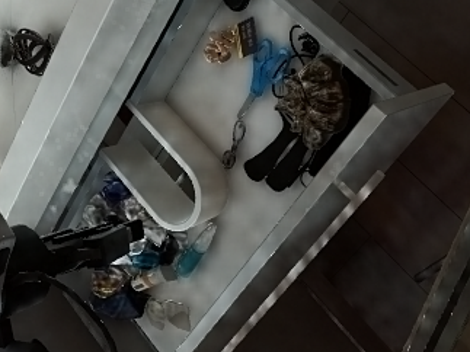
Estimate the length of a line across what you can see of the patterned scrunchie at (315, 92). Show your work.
Physical size ≈ 9.0 cm
Edge pixels: (298, 75), (343, 128)
Apparent size = √((343 − 298)² + (128 − 75)²) = 70 px
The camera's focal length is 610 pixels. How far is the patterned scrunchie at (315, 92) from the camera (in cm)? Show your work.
Depth = focal length × physical size / apparent size = 610 × 9.0 / 70 = 78.4 cm
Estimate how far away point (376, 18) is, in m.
1.432
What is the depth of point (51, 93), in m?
0.769
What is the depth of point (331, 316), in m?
1.501
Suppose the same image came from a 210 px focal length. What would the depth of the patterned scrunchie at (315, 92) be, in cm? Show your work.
Depth = focal length × physical size / apparent size = 210 × 9.0 / 70 = 27.0 cm
